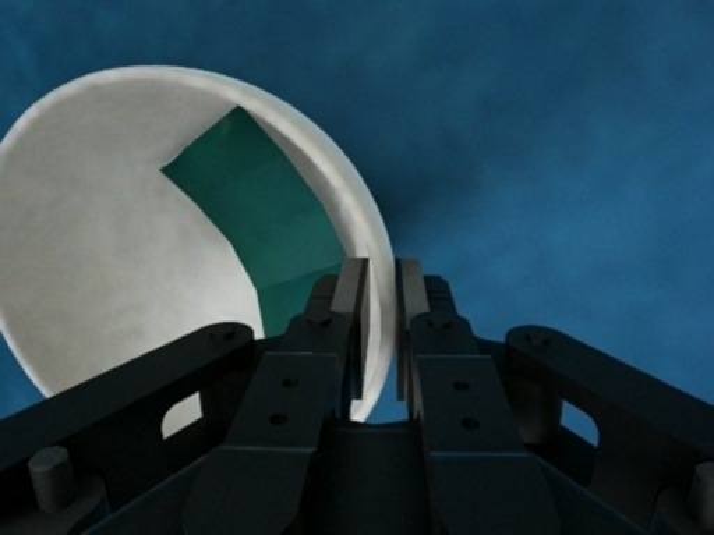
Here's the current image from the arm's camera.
A straight line from the surface at (168, 382) to the surface at (508, 335) would be 62 millimeters long.
The segment joining the surface at (534, 257) and the surface at (269, 415) has a length of 150 millimeters.
The real-world distance between the surface at (149, 520) and the surface at (87, 524) is approximately 17 millimeters.
When the surface at (87, 524) and the surface at (508, 335) are compared by distance to the camera, the closer is the surface at (87, 524).
